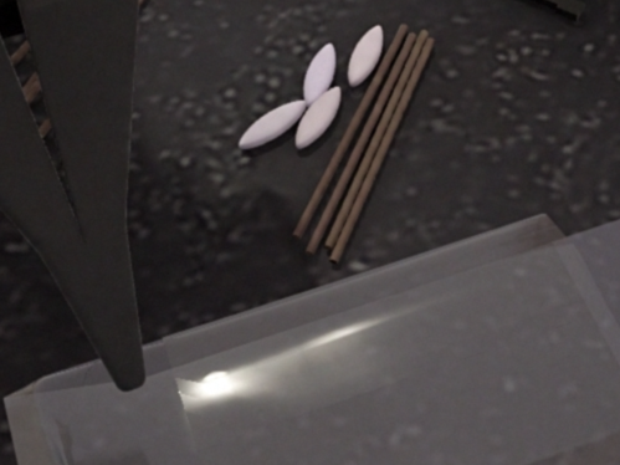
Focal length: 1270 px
the spot at pixel (x=114, y=286) vs the spot at pixel (x=149, y=192), which is further away
Answer:
Looks like the spot at pixel (x=149, y=192).
the spot at pixel (x=523, y=13) vs the spot at pixel (x=97, y=303), which is further away
Answer:
Looks like the spot at pixel (x=523, y=13).
the spot at pixel (x=132, y=386) vs the spot at pixel (x=609, y=49), which is further away
Answer:
Looks like the spot at pixel (x=609, y=49).
